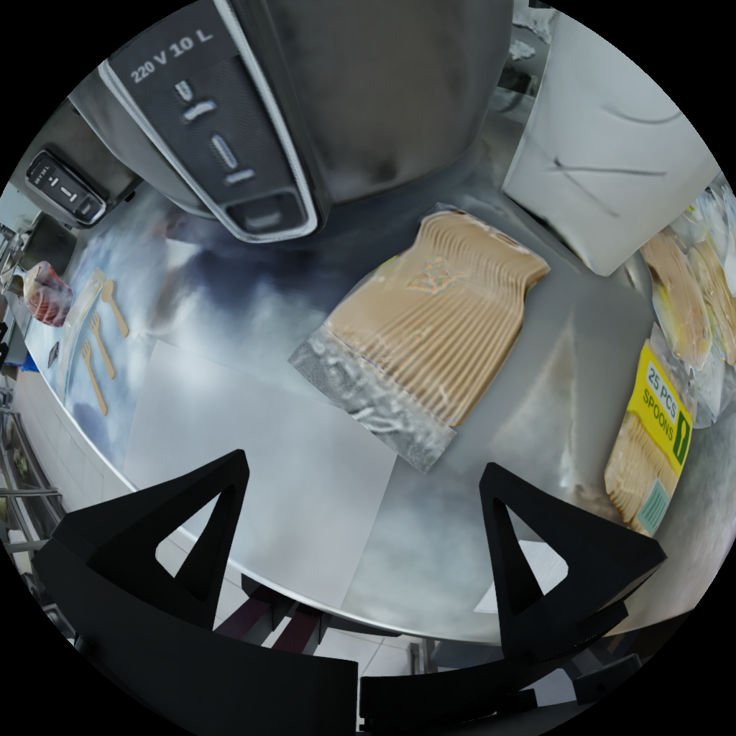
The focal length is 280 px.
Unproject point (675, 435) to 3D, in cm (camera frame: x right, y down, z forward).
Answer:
(25.6, 5.7, 12.5)

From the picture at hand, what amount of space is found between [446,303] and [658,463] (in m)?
0.214

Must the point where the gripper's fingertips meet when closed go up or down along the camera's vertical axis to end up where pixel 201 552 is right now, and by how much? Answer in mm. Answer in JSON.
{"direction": "down", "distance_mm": 24}

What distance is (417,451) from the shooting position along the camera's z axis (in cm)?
16.2

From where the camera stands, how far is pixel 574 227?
0.513ft

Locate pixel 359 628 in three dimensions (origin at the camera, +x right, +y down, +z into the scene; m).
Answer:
(-0.029, 0.832, 0.617)

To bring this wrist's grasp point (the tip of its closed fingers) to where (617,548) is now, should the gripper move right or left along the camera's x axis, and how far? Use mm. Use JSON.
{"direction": "right", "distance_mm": 58}

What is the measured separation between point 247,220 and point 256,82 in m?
0.099

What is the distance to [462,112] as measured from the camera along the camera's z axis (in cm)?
12.7

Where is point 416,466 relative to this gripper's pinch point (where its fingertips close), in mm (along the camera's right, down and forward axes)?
(30, 18, 55)

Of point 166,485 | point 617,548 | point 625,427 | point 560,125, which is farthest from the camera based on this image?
point 625,427

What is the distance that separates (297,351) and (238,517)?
11.7 centimetres

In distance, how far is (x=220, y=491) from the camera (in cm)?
8.0

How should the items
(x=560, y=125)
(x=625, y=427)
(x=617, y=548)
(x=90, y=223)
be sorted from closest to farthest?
1. (x=617, y=548)
2. (x=560, y=125)
3. (x=625, y=427)
4. (x=90, y=223)

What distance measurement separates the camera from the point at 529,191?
0.171 m

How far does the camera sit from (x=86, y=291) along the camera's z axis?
0.253 metres

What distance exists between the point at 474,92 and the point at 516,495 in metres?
0.230

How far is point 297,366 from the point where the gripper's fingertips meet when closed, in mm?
101

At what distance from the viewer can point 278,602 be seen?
0.387 metres

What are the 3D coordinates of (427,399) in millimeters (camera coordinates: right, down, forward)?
(37, 19, 169)

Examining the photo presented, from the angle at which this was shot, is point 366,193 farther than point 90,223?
No

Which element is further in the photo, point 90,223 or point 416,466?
point 90,223

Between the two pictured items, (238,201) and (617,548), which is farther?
(238,201)

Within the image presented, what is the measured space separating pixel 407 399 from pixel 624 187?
0.202 meters

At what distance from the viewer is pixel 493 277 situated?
173mm

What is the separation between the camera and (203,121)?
0.075 m

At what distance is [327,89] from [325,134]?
0.031m
